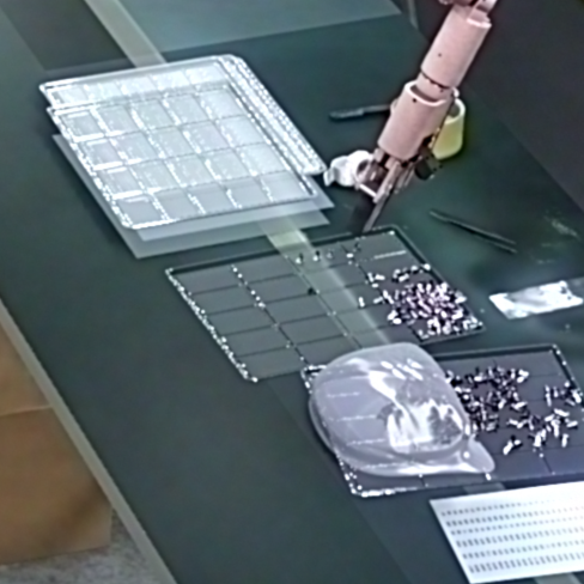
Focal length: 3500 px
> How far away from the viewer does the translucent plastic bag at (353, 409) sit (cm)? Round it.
385 cm from the camera.
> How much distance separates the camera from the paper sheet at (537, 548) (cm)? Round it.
372 cm or so.
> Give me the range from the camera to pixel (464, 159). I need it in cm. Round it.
I'd estimate 440 cm.
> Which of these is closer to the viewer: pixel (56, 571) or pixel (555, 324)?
Pixel (555, 324), I think.
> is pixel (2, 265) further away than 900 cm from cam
No
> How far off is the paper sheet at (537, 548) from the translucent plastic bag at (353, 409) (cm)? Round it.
Close to 27 cm.
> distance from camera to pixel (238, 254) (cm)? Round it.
419 cm.
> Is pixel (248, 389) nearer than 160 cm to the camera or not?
No
